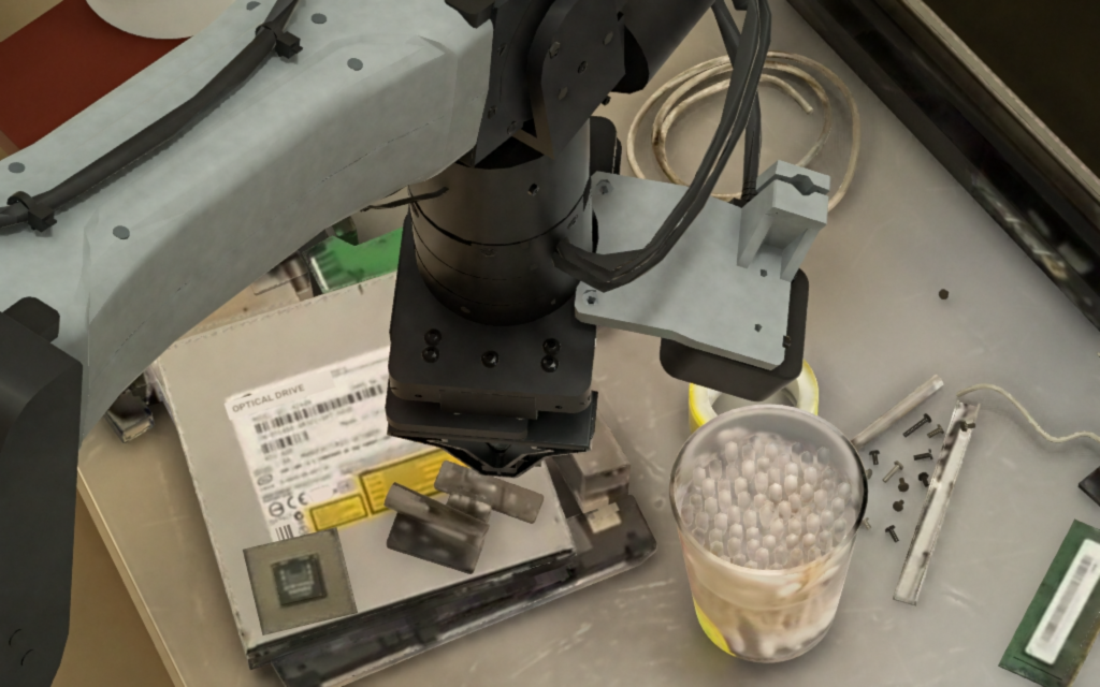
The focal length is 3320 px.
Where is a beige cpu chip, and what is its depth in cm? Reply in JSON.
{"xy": [283, 598], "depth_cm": 121.5}
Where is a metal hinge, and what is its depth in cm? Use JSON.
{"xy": [468, 509], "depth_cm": 122.5}
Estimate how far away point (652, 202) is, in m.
1.069
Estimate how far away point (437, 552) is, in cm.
122.2
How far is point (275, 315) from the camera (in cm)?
126.1
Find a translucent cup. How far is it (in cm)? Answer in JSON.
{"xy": [772, 474], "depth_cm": 117.7}
